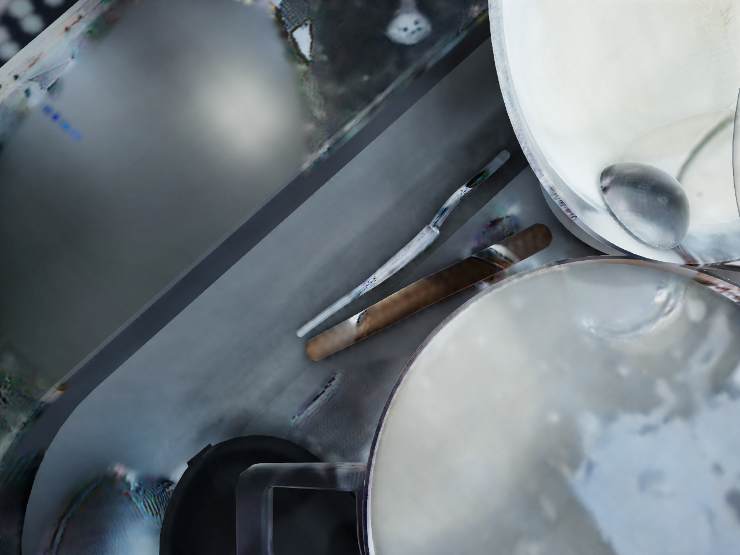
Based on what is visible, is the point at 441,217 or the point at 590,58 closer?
the point at 590,58

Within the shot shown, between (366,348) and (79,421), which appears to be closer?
(79,421)

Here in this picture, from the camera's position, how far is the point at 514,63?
172 millimetres

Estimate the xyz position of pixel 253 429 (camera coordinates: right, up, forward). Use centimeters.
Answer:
(-7.4, -9.7, 30.6)

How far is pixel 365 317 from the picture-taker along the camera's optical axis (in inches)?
11.64

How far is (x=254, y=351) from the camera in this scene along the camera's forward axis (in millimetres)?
299

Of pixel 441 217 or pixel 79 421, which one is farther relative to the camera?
pixel 441 217

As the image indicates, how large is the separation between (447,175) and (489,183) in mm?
33

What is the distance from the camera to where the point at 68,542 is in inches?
8.08

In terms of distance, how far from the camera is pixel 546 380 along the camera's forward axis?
0.194m

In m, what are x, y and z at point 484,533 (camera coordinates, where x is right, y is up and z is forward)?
(0.045, -0.101, 0.189)

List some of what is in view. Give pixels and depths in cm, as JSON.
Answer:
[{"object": "wooden handled utensil", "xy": [380, 315], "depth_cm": 29.5}, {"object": "metal utensil", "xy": [413, 247], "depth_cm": 30.7}, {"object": "metal spoon", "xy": [636, 199], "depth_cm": 18.7}]

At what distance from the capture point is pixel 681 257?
192 millimetres

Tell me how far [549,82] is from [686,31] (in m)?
0.069

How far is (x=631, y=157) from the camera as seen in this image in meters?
0.214

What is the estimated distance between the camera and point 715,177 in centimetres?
21.3

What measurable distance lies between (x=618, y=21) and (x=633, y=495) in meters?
0.192

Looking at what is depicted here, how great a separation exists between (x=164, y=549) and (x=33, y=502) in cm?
7.4
